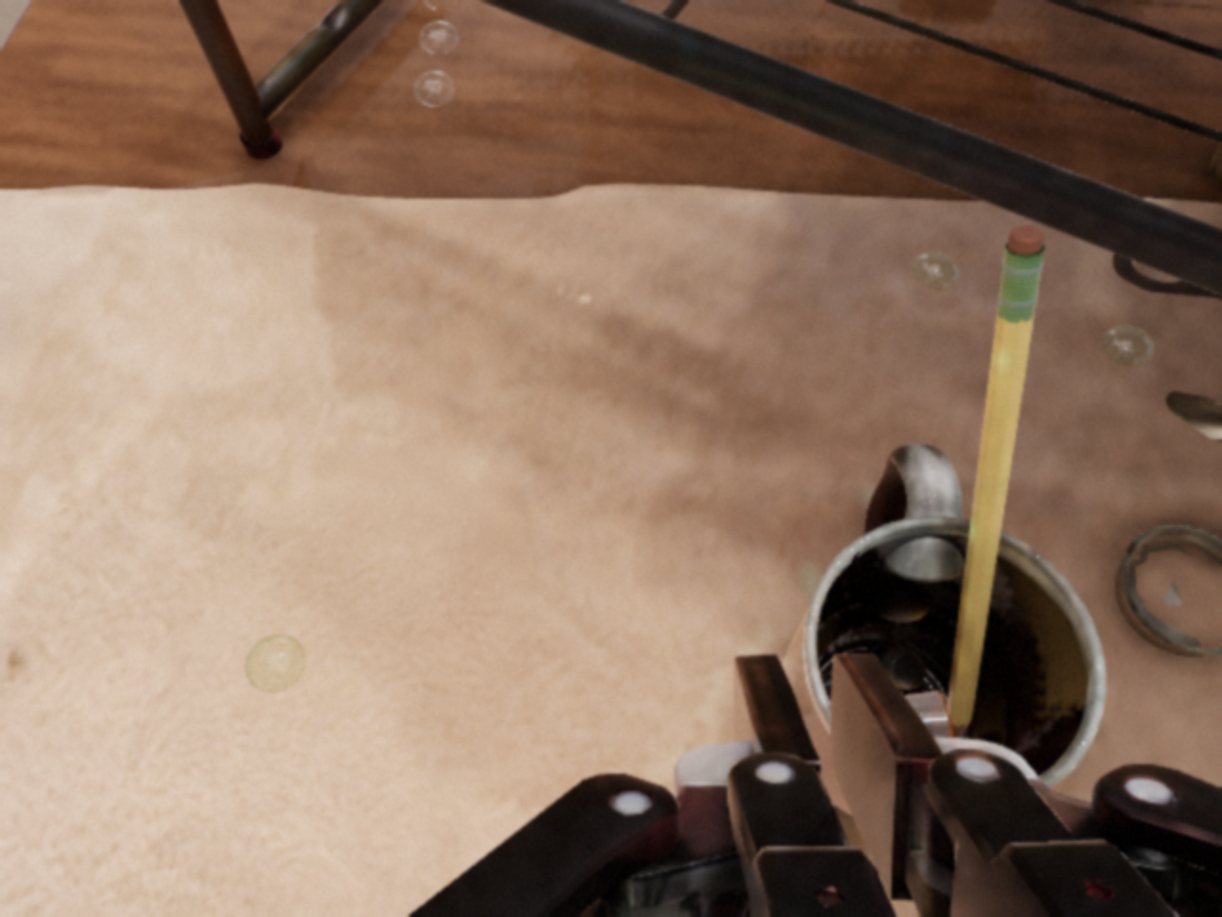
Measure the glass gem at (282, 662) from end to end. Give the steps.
True size ≈ 1.9 cm
Edge pixels: (246, 662), (305, 662)
Size in the image = 305 - 246 = 59 px
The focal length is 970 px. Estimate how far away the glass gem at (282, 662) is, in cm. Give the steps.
Depth = focal length × true size / size in the image = 970 × 1.9 / 59 = 31.2 cm
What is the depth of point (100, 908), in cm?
30.1
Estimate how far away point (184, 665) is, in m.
0.334
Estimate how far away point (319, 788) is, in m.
0.315
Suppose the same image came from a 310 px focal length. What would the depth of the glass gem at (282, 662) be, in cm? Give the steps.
Depth = focal length × true size / size in the image = 310 × 1.9 / 59 = 10.0 cm
